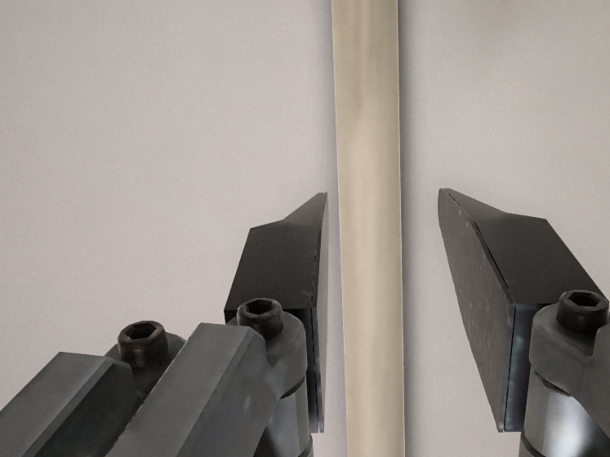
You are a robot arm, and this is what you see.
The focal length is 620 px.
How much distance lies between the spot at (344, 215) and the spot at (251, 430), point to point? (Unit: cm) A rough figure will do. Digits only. 10
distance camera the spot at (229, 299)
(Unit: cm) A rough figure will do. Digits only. 8
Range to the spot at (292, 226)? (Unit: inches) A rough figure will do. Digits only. 4
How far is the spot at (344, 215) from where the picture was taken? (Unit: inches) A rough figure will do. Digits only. 6
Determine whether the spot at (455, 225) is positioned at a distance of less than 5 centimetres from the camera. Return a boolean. False
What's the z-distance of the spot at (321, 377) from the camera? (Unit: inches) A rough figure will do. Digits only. 3
